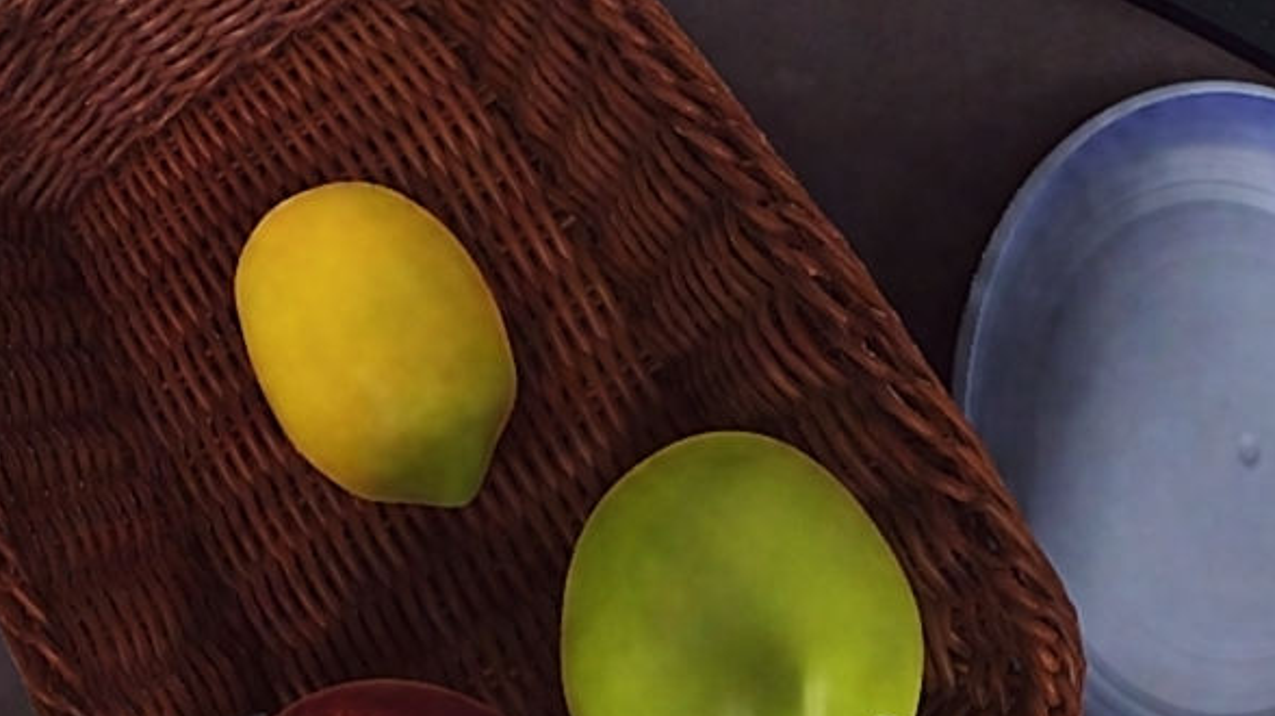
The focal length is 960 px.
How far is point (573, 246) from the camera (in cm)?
23.6
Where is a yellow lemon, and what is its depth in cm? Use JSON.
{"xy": [382, 328], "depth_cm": 18.0}
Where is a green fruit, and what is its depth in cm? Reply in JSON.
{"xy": [764, 651], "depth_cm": 14.4}
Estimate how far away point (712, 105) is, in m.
0.185
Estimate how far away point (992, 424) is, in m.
0.222
